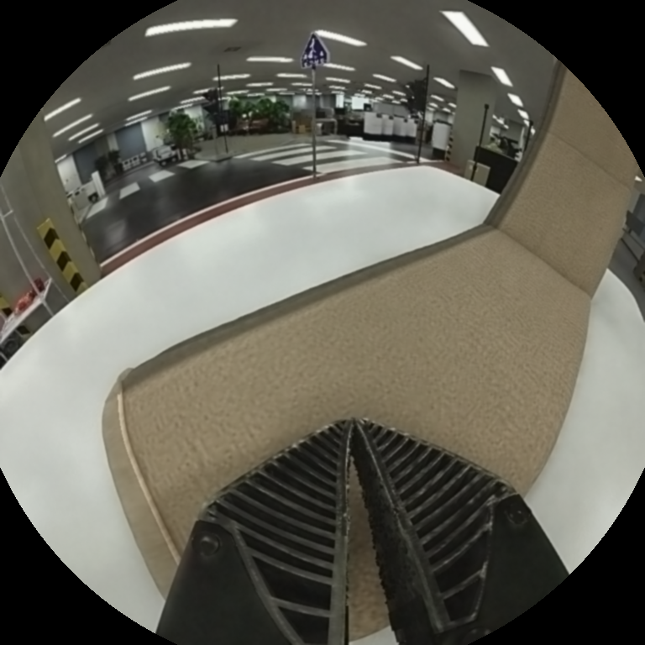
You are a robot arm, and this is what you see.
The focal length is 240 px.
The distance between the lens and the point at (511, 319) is 5 inches.
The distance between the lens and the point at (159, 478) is 3 inches.
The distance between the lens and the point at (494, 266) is 7 inches.
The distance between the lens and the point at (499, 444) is 3 inches.
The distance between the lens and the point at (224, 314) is 6 inches.
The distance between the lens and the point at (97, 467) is 3 inches.
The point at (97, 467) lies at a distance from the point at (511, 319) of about 11 inches.
